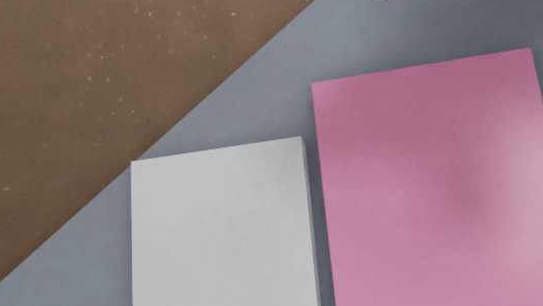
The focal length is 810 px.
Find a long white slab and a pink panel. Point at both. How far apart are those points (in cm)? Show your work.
Long white slab: pixel (208, 263), depth: about 45.7 cm
Pink panel: pixel (433, 194), depth: about 44.9 cm
Difference across the image: about 13.1 cm
Depth difference = 45.7 - 44.9 = 0.8 cm
Total distance = sqrt(difference across the image^2 + depth difference^2) = sqrt(13.1^2 + 0.8^2) = 13.1 cm
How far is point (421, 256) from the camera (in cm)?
43.8
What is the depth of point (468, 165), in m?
0.451
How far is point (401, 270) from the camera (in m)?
0.437
